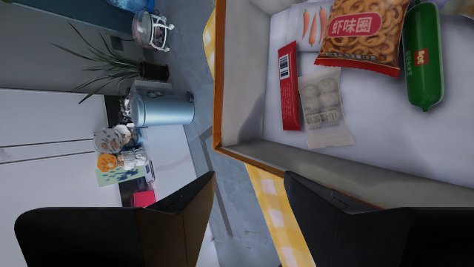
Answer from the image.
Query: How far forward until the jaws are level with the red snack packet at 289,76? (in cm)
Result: 13.6
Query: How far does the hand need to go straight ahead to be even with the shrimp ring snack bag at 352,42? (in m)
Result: 0.058
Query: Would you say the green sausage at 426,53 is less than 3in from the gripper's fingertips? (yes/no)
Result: No
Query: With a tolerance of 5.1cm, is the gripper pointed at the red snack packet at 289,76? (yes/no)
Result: No
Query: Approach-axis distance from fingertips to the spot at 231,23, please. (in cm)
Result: 13.2
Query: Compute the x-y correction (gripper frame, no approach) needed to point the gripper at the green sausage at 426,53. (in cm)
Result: 14.7 right and 8.9 up
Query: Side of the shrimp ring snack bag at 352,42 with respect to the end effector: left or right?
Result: right
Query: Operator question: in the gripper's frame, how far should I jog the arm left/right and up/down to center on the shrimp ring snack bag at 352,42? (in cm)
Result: 9.4 right and 10.0 up
